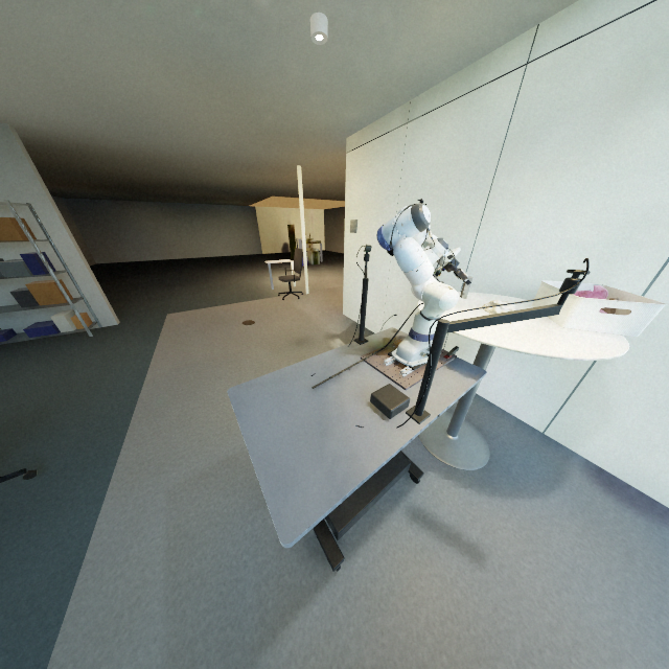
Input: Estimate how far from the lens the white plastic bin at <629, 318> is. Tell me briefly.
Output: 90.7 cm or so.
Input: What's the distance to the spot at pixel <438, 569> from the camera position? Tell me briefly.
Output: 103.2 cm, roughly.
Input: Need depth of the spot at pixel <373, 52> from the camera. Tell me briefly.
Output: 143.3 cm.
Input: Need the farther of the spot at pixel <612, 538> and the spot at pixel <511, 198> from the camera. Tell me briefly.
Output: The spot at pixel <511, 198>, it's more distant.
